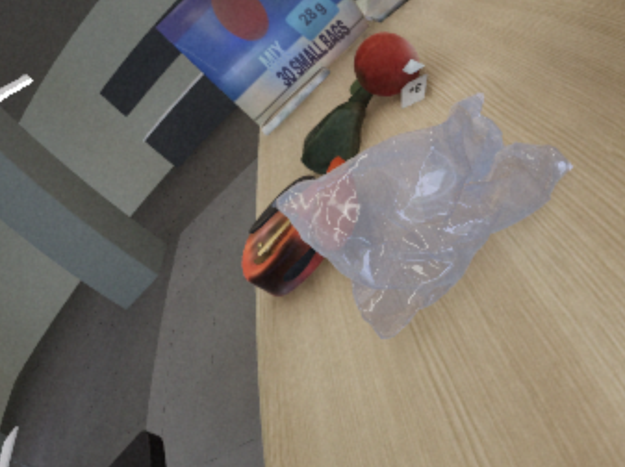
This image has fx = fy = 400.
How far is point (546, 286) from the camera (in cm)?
19.1
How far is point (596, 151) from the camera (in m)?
0.22
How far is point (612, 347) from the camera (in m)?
0.15
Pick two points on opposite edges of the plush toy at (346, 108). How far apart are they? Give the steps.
Real size: about 17.5 cm
Edge pixels: (302, 147), (415, 50)
Size in pixels = sqrt((415 - 302)^2 + (147 - 50)^2) = 149 px
